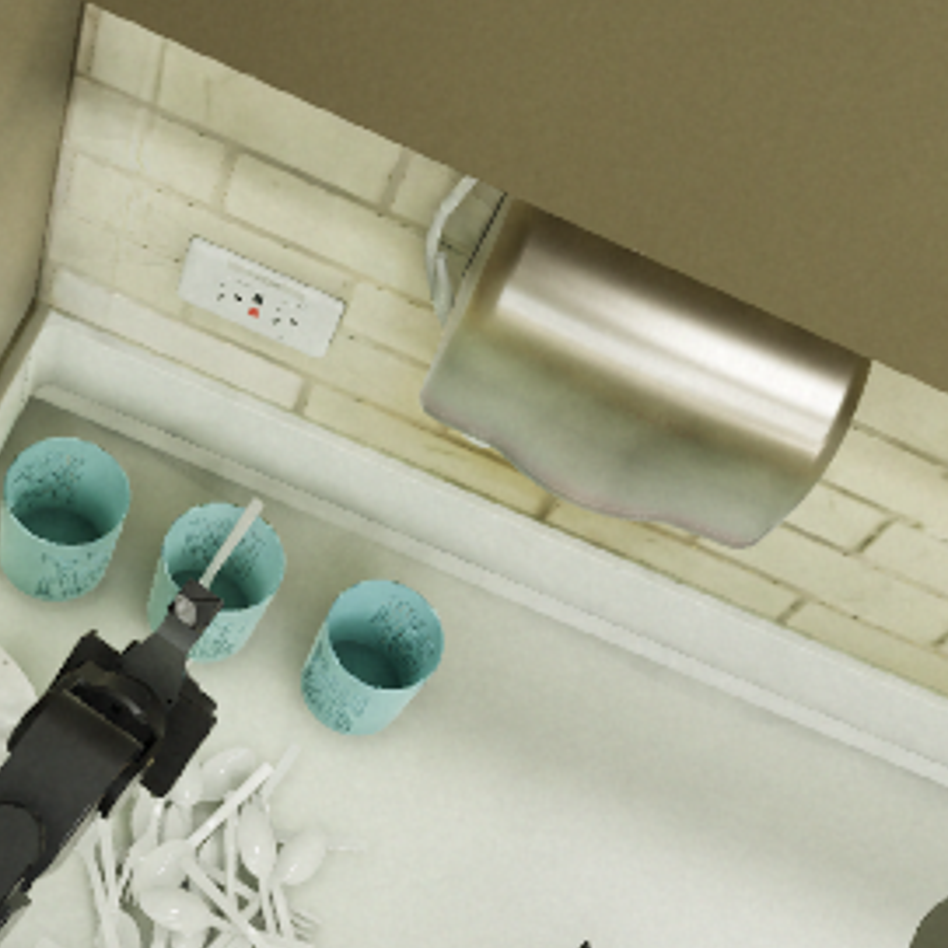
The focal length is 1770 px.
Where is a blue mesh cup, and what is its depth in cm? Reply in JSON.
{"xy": [47, 568], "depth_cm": 131.4}
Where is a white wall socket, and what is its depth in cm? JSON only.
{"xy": [288, 316], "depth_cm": 128.8}
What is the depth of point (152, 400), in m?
1.424
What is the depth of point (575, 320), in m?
1.021
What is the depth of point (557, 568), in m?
1.456
